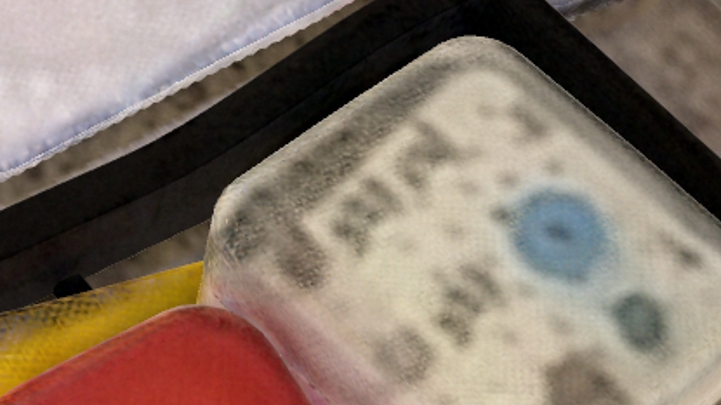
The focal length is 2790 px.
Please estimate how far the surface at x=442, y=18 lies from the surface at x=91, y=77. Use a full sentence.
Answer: In the real scene, the surface at x=442, y=18 and the surface at x=91, y=77 are separated by 5.7 cm, point to point.
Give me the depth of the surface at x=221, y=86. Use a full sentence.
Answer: In this image, the depth of the surface at x=221, y=86 is roughly 46.1 cm.
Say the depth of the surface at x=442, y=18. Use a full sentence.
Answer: Measured from the camera, the surface at x=442, y=18 is 44.5 cm away.
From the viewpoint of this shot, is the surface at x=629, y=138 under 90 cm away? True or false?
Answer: True.
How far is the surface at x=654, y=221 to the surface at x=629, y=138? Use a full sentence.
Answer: The 3D distance between the surface at x=654, y=221 and the surface at x=629, y=138 comes to 5.2 cm.
